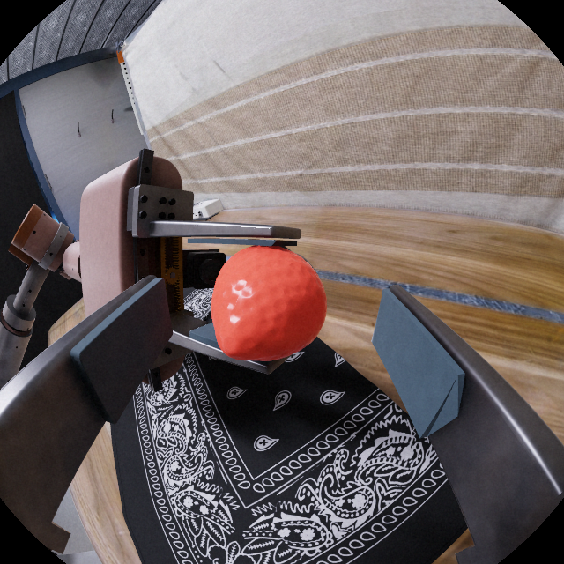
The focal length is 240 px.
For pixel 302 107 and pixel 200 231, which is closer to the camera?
pixel 200 231

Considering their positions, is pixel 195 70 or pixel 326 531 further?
pixel 195 70

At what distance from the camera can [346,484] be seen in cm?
13.5

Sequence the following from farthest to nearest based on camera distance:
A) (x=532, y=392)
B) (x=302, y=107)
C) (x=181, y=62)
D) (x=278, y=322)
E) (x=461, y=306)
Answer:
(x=181, y=62)
(x=302, y=107)
(x=461, y=306)
(x=532, y=392)
(x=278, y=322)

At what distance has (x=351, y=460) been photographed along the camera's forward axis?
0.491 feet

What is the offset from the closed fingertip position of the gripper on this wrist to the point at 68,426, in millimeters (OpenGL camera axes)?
(-38, -18, 49)

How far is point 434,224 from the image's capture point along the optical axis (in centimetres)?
38.5

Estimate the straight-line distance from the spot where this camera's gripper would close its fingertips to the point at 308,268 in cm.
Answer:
1.9

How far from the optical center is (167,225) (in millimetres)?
102

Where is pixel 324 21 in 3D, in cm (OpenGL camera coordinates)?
(8.2, 49.8, -27.1)

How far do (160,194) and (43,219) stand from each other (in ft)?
0.693

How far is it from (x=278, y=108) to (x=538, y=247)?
60.3 centimetres

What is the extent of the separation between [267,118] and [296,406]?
0.594 meters

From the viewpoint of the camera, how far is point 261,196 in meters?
0.689

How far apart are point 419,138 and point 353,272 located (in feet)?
0.985

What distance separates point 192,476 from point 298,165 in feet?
2.007

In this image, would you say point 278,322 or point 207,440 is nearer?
point 278,322

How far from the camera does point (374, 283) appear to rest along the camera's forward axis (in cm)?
31.0

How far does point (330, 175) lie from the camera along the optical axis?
52.0 centimetres

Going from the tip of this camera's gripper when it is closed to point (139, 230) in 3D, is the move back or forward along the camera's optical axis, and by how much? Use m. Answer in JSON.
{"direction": "forward", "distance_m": 0.027}

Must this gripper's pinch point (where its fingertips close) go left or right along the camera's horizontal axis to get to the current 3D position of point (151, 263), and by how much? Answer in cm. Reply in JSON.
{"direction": "left", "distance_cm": 7.3}

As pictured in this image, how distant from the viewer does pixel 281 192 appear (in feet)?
2.087

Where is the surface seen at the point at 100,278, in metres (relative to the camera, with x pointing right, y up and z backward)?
(-0.115, 0.003, -0.126)

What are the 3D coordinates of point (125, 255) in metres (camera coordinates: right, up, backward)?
(-0.084, 0.014, -0.112)

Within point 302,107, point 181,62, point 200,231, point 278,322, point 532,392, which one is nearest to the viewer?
point 278,322

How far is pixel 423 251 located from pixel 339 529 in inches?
14.29

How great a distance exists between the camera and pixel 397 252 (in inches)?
13.78
